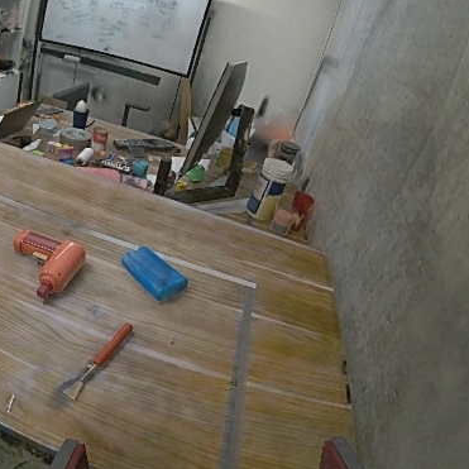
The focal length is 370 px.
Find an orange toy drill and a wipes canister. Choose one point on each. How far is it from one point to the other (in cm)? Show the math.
Orange toy drill: pixel (57, 273), depth ≈ 60.1 cm
Wipes canister: pixel (274, 181), depth ≈ 123.5 cm
Gap across the image ≈ 55.7 cm
Depth gap = 123.5 − 60.1 = 63.4 cm
Straight-line distance = √(gap across the image² + depth gap²) = √(55.7² + 63.4²) = 84.4 cm
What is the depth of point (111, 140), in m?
1.561
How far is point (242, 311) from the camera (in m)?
0.714
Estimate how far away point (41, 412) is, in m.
0.423
